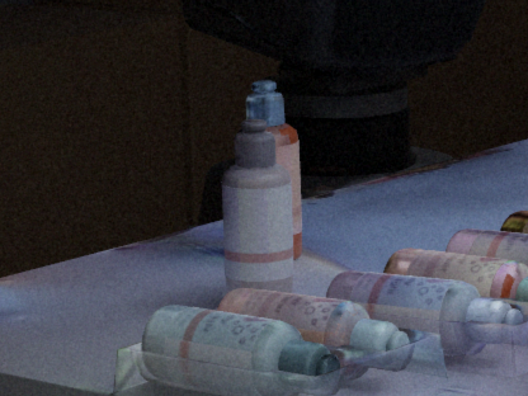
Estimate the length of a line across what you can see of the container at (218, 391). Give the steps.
Physical size ≈ 12.3 cm
Edge pixels: (109, 393), (446, 375)
Size in the image = √((446 - 109)² + (393 - 375)²) = 337 px
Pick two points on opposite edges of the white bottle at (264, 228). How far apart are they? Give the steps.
Physical size ≈ 2.8 cm
Edge pixels: (223, 230), (293, 228)
Size in the image = √((293 - 223)² + (230 - 228)²) = 70 px
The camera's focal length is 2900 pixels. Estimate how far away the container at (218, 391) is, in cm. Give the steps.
Depth = focal length · physical size / size in the image = 2900 · 12.3 / 337 = 105.8 cm
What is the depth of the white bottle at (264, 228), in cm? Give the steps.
Depth = focal length · physical size / size in the image = 2900 · 2.8 / 70 = 116.0 cm
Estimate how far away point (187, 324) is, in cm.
104.0
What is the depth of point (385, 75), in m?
1.588
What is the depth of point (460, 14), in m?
1.580
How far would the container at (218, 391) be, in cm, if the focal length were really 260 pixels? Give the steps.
Depth = focal length · physical size / size in the image = 260 · 12.3 / 337 = 9.5 cm
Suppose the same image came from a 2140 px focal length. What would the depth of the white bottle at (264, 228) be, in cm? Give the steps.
Depth = focal length · physical size / size in the image = 2140 · 2.8 / 70 = 85.6 cm
